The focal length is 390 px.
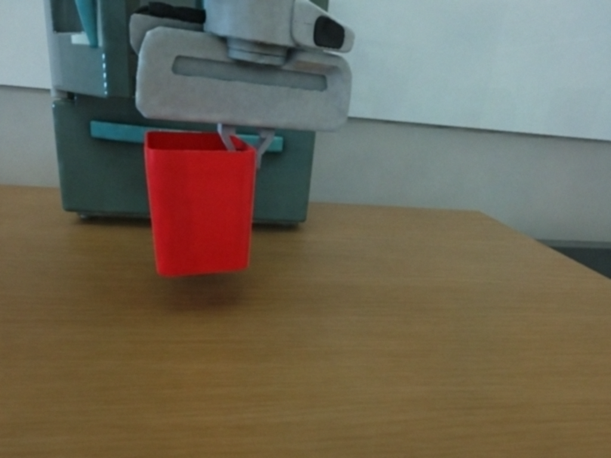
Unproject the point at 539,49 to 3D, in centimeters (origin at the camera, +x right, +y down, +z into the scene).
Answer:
(53.5, -41.2, 90.2)

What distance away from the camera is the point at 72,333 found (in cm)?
35.6

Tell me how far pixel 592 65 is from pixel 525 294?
2.424 ft

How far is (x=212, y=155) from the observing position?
1.101ft

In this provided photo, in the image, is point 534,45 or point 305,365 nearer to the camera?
point 305,365

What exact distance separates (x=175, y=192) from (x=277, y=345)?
167 mm

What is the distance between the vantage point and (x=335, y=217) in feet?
2.56

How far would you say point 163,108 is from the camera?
13.46 inches

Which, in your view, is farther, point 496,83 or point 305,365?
point 496,83

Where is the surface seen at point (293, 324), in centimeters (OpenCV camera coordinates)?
(-1.2, 9.8, 40.3)

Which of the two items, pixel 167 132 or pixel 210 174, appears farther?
pixel 167 132

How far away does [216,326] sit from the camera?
387 millimetres

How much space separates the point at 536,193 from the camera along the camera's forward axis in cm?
103.4

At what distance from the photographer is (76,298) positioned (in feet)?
1.35

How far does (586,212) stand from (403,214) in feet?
1.98

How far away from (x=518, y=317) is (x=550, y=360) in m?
0.08

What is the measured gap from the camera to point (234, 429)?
273mm
